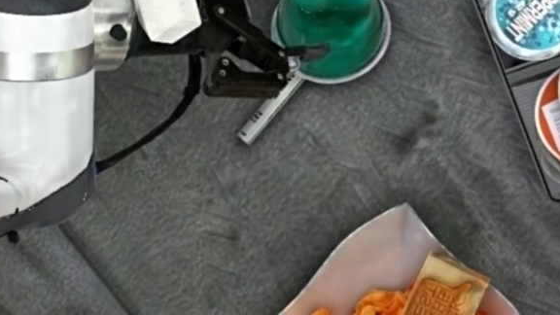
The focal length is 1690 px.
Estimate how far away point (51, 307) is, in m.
1.429
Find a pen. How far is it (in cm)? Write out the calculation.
Position in the image: (266, 107)
Opposite edges: (242, 140), (297, 75)
Span in pixels = sqrt((297 - 242)^2 + (140 - 75)^2) = 85 px
Actual span: about 7.2 cm
Distance = focal length * actual span / span in pixels = 1690 * 7.2 / 85 = 143.2 cm
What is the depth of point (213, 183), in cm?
143.9
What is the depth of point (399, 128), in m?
1.434
